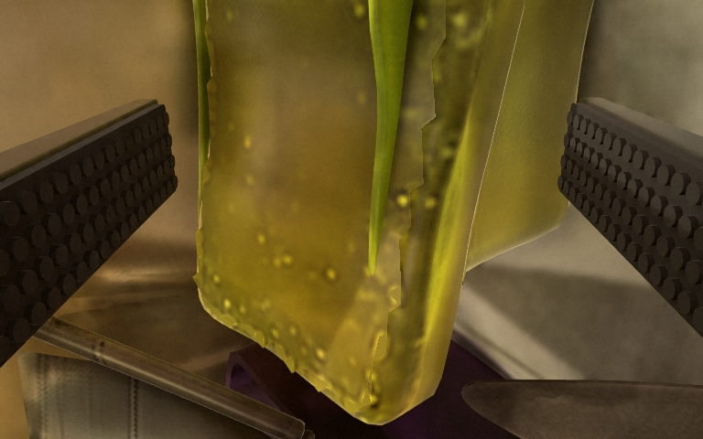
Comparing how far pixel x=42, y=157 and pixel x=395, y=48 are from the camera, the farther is pixel x=395, y=48.
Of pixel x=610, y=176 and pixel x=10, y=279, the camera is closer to pixel x=10, y=279.
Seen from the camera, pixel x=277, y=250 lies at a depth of 13.9 centimetres.
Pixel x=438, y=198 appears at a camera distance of 11.4 centimetres.
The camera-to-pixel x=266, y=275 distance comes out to 14.3 centimetres.
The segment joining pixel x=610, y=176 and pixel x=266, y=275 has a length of 8.7 centimetres.
